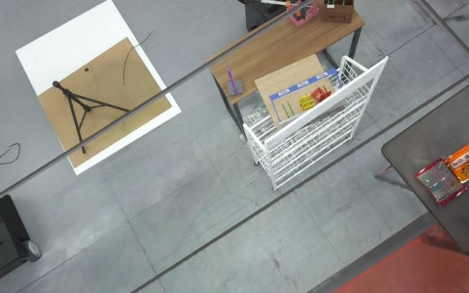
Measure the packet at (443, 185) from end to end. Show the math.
Real size ≈ 22.4 cm
Edges: (427, 166), (453, 197)
Size in the image = √((453 − 427)² + (197 − 166)²) = 40 px
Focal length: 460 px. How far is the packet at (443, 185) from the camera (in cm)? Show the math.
Distance = focal length × real size ÷ size in the image = 460 × 22.4 ÷ 40 = 257.6 cm
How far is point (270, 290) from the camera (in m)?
3.301
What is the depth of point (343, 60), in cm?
259.7
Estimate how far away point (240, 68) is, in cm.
280.2
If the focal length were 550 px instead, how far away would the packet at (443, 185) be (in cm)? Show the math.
Distance = focal length × real size ÷ size in the image = 550 × 22.4 ÷ 40 = 308.0 cm
